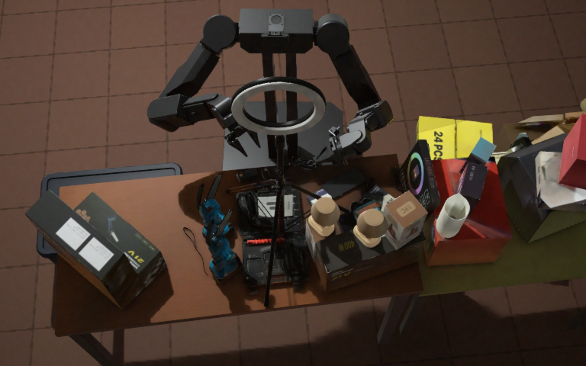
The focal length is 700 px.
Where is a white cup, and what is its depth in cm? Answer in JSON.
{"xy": [455, 206], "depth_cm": 243.8}
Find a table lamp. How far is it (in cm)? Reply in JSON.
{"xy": [326, 220], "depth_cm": 235.1}
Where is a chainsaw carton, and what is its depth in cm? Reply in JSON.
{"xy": [88, 242], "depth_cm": 230.0}
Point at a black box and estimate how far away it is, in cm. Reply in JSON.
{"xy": [338, 271], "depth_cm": 240.7}
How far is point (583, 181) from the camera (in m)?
2.384
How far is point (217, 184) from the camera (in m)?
2.414
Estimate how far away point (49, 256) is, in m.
3.129
